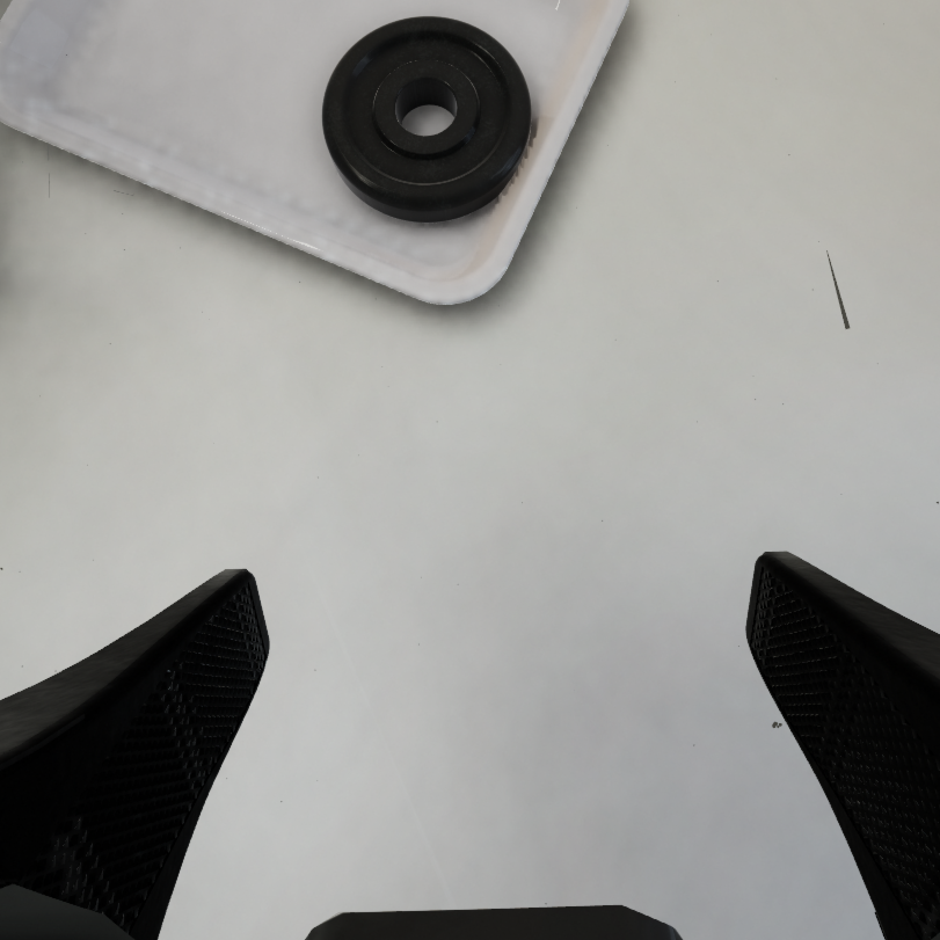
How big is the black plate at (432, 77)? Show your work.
True size ≈ 9.3 cm
Opposite edges: (322, 119), (531, 119)
Size in the image = 531 − 322 = 209 px
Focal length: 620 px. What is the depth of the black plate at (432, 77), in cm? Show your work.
Depth = focal length × true size / size in the image = 620 × 9.3 / 209 = 27.6 cm
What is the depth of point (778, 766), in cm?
25.8
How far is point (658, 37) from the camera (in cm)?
30.2
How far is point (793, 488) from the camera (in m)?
0.273
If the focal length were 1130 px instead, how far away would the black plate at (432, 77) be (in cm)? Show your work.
Depth = focal length × true size / size in the image = 1130 × 9.3 / 209 = 50.3 cm
